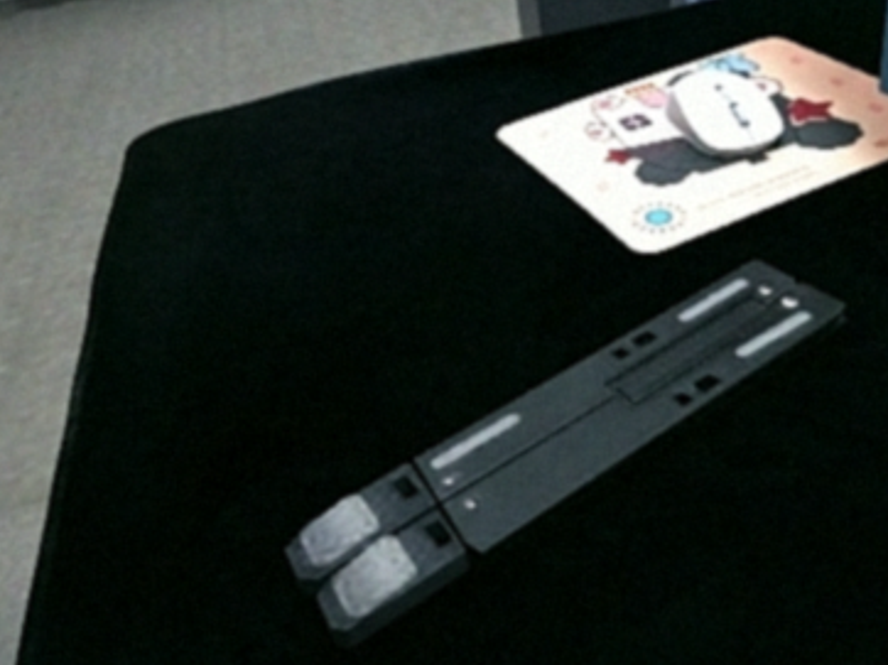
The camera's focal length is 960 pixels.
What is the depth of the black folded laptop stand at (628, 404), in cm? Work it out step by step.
Actual span ≈ 27.9 cm
Edges: (310, 596), (819, 290)
Span in pixels = √((819 - 310)² + (596 - 290)²) = 594 px
Depth = focal length × actual span / span in pixels = 960 × 27.9 / 594 = 45.1 cm
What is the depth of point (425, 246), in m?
0.593
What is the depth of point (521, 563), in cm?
38.6
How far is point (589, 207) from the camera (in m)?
0.603
